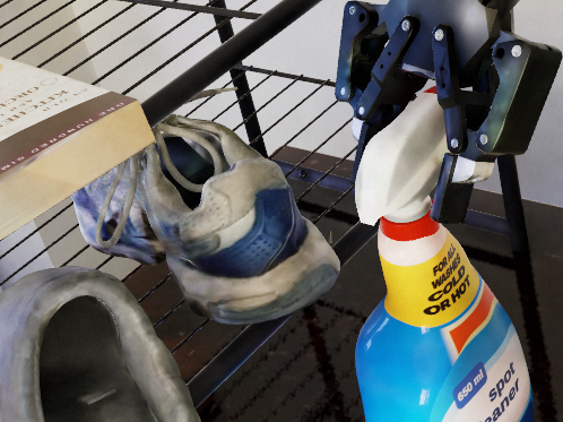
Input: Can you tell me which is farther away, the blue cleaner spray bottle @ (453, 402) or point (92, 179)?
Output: The blue cleaner spray bottle @ (453, 402).
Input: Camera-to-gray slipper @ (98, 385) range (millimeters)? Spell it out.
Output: Six hundred thirty-eight millimetres.
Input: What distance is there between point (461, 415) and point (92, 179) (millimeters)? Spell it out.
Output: Two hundred sixty-eight millimetres.
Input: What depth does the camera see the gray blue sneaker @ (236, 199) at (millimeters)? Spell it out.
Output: Six hundred thirty-five millimetres.
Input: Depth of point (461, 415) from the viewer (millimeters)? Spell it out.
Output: Six hundred forty-seven millimetres.
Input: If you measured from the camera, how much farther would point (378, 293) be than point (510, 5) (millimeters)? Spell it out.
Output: Three hundred forty-two millimetres.
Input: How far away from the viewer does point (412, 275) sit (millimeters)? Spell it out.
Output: Six hundred fourteen millimetres.
